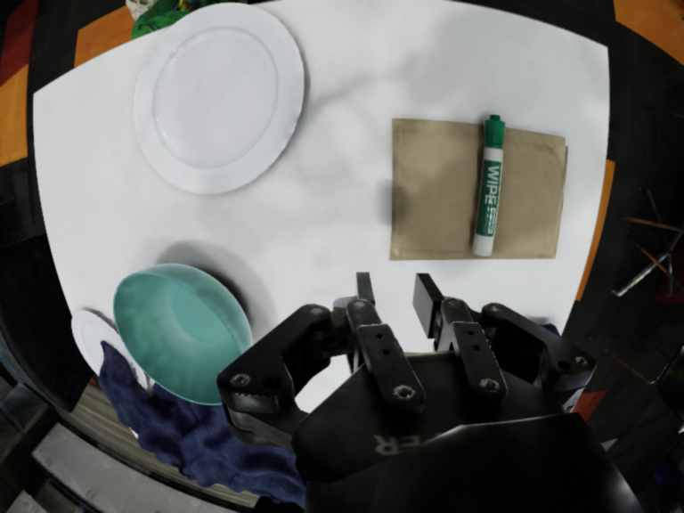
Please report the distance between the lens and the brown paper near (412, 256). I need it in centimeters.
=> 27.1 centimeters
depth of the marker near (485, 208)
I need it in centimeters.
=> 22.9 centimeters
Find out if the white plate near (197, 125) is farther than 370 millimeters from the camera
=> no
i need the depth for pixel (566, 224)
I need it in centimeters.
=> 24.1 centimeters
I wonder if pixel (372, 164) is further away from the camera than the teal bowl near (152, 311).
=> no
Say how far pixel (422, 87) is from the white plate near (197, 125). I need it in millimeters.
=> 207 millimeters
